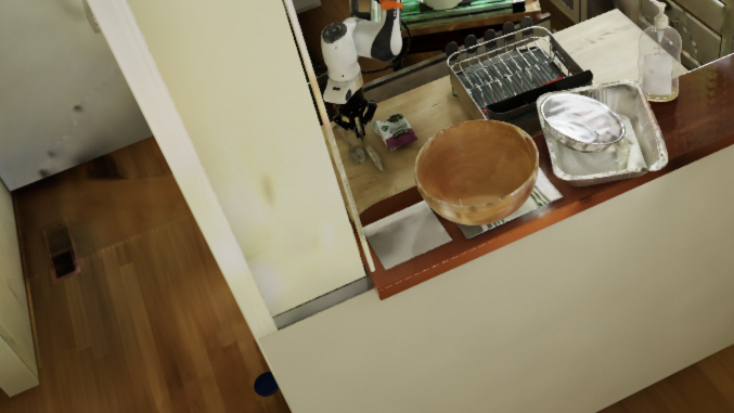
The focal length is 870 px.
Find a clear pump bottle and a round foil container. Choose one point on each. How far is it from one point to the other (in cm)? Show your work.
Clear pump bottle: pixel (653, 46), depth ≈ 206.1 cm
Round foil container: pixel (566, 118), depth ≈ 205.2 cm
Difference across the image ≈ 27.1 cm
Depth difference = 206.1 − 205.2 = 0.9 cm
Total distance = √(difference across the image² + depth difference²) = √(27.1² + 0.9²) = 27.1 cm
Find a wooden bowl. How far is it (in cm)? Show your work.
Location: (477, 185)
Edge pixels: (414, 172), (537, 172)
Apparent size = 537 − 414 = 123 px
Actual size ≈ 28.2 cm
Depth = focal length × actual size ÷ apparent size = 870 × 28.2 ÷ 123 = 199.5 cm
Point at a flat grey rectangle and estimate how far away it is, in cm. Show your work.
Location: (399, 230)
Edge pixels: (373, 249), (437, 220)
Apparent size = √((437 − 373)² + (249 − 220)²) = 70 px
Actual size ≈ 16.5 cm
Depth = focal length × actual size ÷ apparent size = 870 × 16.5 ÷ 70 = 205.1 cm
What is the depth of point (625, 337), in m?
2.566
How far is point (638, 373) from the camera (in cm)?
274.6
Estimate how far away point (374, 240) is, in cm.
199.6
